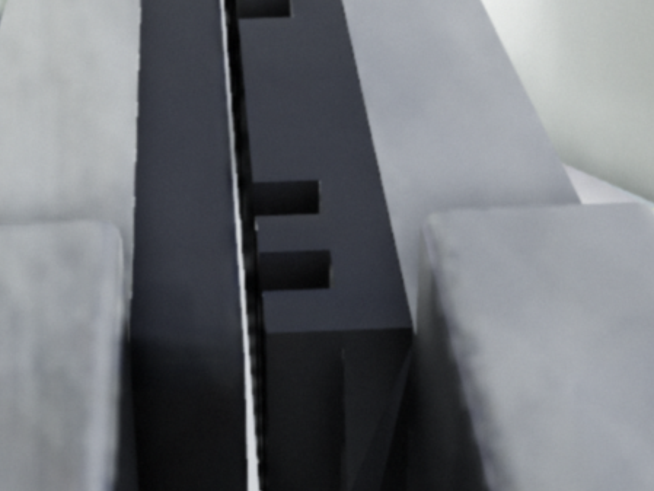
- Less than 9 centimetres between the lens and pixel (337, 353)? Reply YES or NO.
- YES
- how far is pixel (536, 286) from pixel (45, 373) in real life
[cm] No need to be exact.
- 1 centimetre
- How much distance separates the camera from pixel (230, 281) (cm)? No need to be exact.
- 5 centimetres
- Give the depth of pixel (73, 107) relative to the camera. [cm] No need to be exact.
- 6 centimetres
